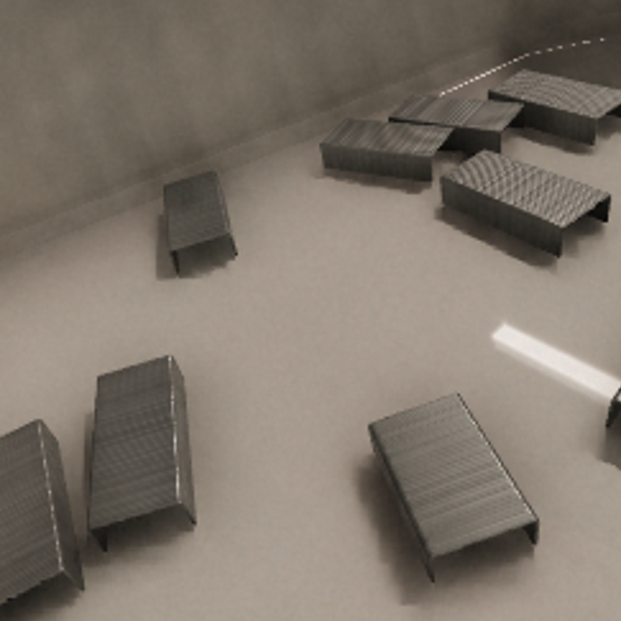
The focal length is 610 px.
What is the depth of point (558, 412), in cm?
8.1
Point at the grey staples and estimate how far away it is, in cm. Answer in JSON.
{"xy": [537, 90], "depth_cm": 13.3}
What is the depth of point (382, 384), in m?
0.091
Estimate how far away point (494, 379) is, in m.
0.087
